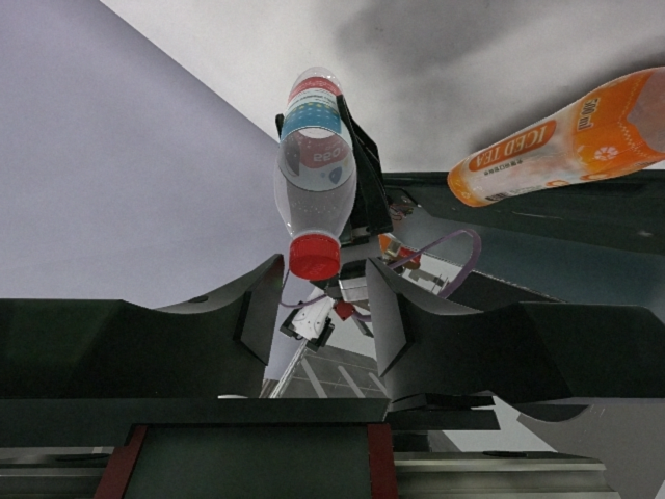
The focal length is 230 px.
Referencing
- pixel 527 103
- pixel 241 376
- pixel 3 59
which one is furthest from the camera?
pixel 3 59

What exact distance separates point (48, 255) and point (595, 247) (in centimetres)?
108.8

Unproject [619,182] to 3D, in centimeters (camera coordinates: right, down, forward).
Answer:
(30.2, -7.0, 24.3)

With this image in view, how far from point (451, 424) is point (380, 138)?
403 mm

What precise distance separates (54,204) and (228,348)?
0.78 meters

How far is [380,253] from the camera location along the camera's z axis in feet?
0.78

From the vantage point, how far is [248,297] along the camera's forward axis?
86mm

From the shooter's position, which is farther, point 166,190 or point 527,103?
point 166,190

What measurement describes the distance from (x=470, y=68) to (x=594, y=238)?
0.30 meters

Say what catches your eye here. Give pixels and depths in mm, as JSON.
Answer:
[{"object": "clear bottle", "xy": [310, 204], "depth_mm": 143}, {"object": "red bottle cap", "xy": [317, 252], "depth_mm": 128}]

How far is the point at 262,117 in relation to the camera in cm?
58.8

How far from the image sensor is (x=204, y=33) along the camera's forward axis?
382 mm

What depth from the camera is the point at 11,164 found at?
1.615ft

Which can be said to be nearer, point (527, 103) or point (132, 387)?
point (132, 387)

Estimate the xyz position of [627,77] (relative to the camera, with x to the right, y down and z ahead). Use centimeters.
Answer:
(18.6, -10.9, 14.6)

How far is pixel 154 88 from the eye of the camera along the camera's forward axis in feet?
1.86

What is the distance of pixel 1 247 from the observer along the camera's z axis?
51.5cm

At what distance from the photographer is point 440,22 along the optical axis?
18.9cm
